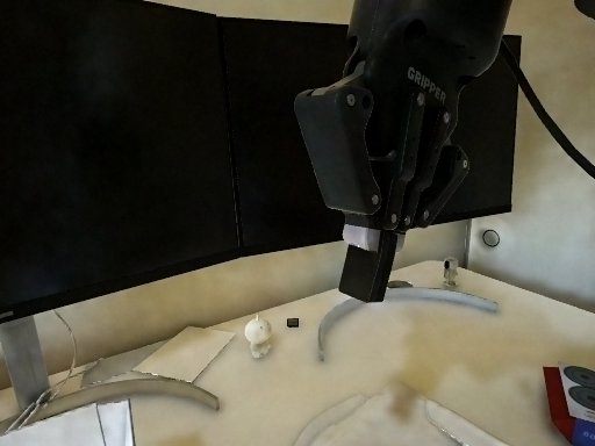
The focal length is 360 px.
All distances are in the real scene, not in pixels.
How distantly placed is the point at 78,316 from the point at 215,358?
0.25m

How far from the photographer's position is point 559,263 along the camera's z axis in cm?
95.1

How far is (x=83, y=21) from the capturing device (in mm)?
408

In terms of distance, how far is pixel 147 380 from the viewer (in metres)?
0.55

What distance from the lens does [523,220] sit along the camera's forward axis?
1014mm

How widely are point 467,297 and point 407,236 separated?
0.28 m

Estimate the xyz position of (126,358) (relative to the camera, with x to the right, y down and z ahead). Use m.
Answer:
(-0.309, 0.244, 0.642)

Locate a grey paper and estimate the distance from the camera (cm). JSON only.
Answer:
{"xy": [112, 368], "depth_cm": 61.4}

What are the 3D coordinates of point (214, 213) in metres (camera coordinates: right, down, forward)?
(-0.127, -0.015, 0.545)

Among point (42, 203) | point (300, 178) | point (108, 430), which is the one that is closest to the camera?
point (108, 430)

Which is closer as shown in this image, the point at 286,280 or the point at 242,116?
the point at 242,116

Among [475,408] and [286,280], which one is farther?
[286,280]

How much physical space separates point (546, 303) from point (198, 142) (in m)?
0.79

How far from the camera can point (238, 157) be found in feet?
1.82

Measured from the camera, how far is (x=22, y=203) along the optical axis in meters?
0.40

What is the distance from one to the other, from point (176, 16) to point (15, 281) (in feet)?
1.25

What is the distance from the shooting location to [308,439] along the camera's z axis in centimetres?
45.5

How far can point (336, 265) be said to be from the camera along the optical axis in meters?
0.91
